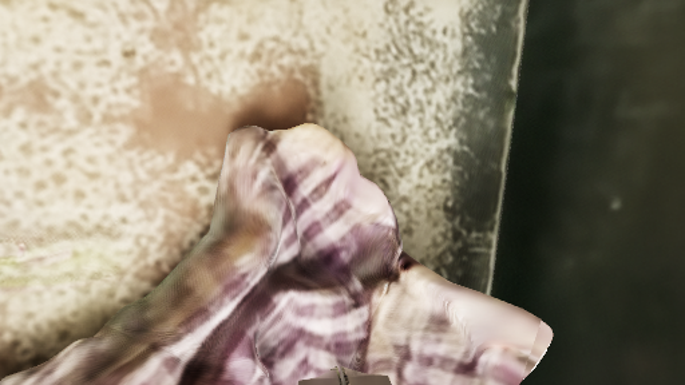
### Can you tell how far the spot at pixel (15, 122) is from the camera (centimeters)? Answer in JSON.
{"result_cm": 23.5}

### What depth does the camera see the spot at pixel (42, 149) at (centimeters)? Answer in JSON.
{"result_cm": 23.9}

### What's the distance to the spot at pixel (387, 107) from the camera position (centimeters)? Answer in JSON.
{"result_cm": 30.3}

### Camera-to-spot at pixel (454, 249) range (centimeters)? Answer in JSON.
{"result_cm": 32.3}

### From where this photo was taken, how far away is the spot at pixel (220, 173) (centimeters)? Answer in JSON.
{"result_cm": 26.9}

### Depth of the spot at pixel (216, 146) from the viewer (centimeters)? Answer in JSON.
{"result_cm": 26.8}

### What is the depth value of the spot at pixel (240, 98) (centimeters)? Answer in JSON.
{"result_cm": 27.2}

### The spot at pixel (240, 98) and the spot at pixel (454, 249): distance (centimeters)? Answer in JSON.
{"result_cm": 11.9}

